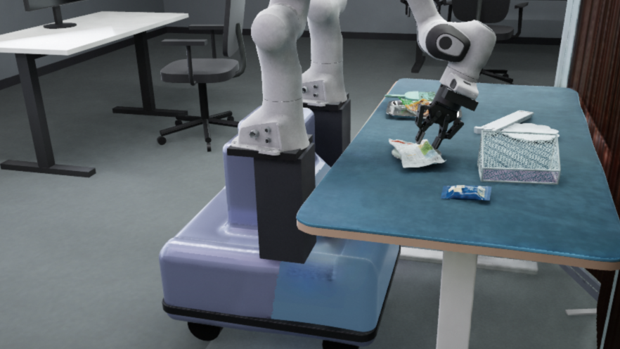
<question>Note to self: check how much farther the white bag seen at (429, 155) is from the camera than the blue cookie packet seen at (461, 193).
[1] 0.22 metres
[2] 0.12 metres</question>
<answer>1</answer>
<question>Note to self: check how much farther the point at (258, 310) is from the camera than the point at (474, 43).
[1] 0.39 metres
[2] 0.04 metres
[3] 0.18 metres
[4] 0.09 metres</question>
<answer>1</answer>
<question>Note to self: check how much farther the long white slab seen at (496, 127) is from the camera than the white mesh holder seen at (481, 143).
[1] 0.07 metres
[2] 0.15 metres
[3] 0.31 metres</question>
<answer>3</answer>
